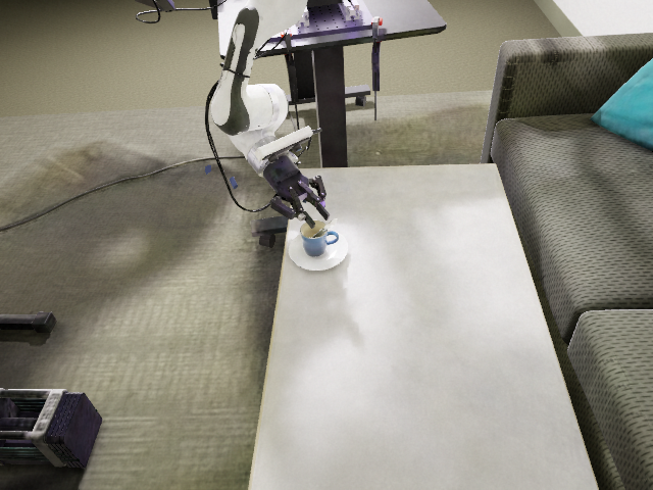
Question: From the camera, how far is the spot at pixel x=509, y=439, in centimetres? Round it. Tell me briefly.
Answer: Along the camera's viewing axis, the spot at pixel x=509, y=439 is 90 cm out.

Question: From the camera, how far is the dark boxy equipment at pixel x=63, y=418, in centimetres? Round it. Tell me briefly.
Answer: Along the camera's viewing axis, the dark boxy equipment at pixel x=63, y=418 is 131 cm out.

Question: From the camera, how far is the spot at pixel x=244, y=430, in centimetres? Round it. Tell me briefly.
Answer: Along the camera's viewing axis, the spot at pixel x=244, y=430 is 142 cm out.

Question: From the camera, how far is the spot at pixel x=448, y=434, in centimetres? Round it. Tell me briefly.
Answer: Along the camera's viewing axis, the spot at pixel x=448, y=434 is 91 cm out.

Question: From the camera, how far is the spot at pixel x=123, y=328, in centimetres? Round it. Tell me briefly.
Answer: Along the camera's viewing axis, the spot at pixel x=123, y=328 is 170 cm out.

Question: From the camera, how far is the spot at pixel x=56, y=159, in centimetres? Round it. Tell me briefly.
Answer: Along the camera's viewing axis, the spot at pixel x=56, y=159 is 244 cm out.

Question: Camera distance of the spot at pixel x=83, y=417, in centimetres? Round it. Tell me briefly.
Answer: Measured from the camera, the spot at pixel x=83, y=417 is 136 cm away.

